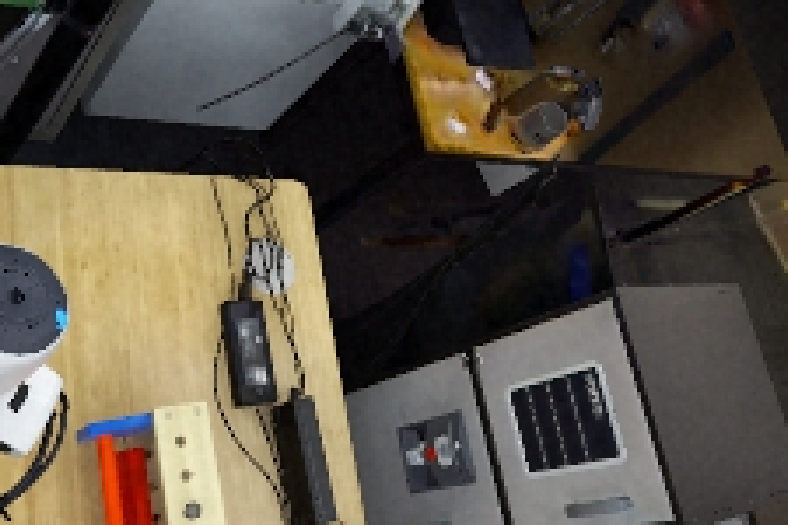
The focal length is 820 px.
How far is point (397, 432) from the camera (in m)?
1.405
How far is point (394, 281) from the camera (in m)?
2.452
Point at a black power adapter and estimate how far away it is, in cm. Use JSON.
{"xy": [250, 358], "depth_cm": 117.8}
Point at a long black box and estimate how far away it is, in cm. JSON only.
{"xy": [306, 449], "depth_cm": 112.9}
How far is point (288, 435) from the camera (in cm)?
115.3
